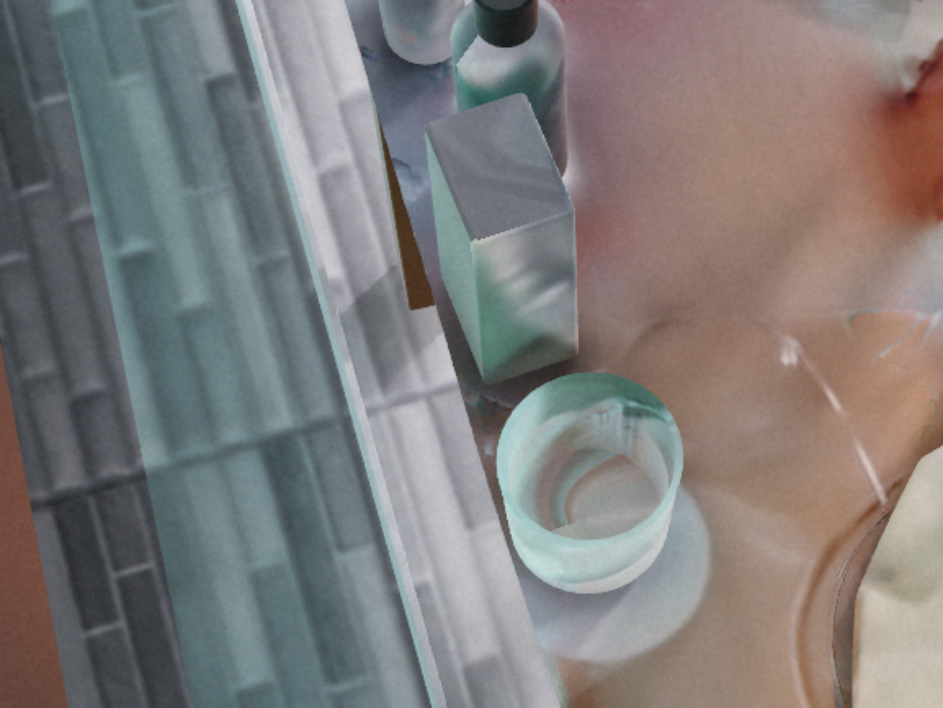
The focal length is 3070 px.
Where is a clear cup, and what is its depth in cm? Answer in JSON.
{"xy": [600, 474], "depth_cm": 89.2}
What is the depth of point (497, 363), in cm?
89.1
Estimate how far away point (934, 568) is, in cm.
87.2
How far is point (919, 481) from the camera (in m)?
0.882
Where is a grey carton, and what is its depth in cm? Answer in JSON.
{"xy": [507, 195], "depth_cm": 82.3}
